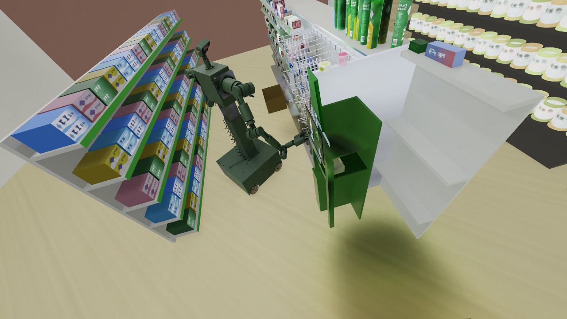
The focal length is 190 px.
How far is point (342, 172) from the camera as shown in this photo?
134.6cm

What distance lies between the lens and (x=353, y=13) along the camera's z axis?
121.5cm

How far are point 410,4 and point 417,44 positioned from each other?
7.38 inches

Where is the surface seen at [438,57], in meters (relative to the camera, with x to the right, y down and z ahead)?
(0.739, -0.484, 0.919)

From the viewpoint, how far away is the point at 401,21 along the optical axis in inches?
39.68

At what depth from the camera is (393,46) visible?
1.10 metres

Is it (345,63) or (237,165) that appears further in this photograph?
(237,165)

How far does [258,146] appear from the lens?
2383mm

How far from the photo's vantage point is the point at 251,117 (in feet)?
4.64

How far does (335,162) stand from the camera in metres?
1.34

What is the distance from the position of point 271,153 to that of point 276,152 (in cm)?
6.4

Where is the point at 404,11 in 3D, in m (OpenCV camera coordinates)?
(0.610, -0.747, 0.975)

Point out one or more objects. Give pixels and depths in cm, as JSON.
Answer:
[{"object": "green spray can", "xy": [372, 27], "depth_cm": 108.4}, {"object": "cardboard box", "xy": [275, 102], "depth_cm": 326.6}, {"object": "long carton", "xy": [435, 48], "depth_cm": 92.0}, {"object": "low carton", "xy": [417, 48], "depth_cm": 100.9}]

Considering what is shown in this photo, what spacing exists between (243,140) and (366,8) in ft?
4.86

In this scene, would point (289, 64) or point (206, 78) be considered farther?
point (289, 64)

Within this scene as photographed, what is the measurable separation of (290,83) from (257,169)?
996 mm

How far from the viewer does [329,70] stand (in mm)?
1039

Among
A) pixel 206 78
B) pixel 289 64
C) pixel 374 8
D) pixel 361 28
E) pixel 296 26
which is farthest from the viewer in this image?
pixel 289 64
